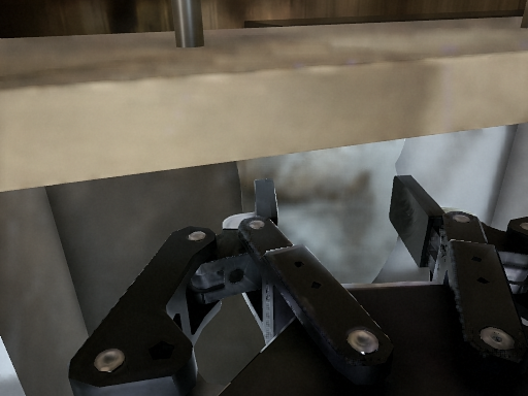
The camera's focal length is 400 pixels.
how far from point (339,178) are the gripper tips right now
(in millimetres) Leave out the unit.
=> 11
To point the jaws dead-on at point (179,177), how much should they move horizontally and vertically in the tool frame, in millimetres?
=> 67 to the left / 5 up
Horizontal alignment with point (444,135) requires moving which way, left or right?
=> right
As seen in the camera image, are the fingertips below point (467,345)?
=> no
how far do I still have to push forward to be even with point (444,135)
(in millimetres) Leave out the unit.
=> 49
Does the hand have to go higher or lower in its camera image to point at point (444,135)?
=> up
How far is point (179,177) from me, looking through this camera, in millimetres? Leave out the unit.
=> 179
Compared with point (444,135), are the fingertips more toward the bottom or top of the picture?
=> bottom
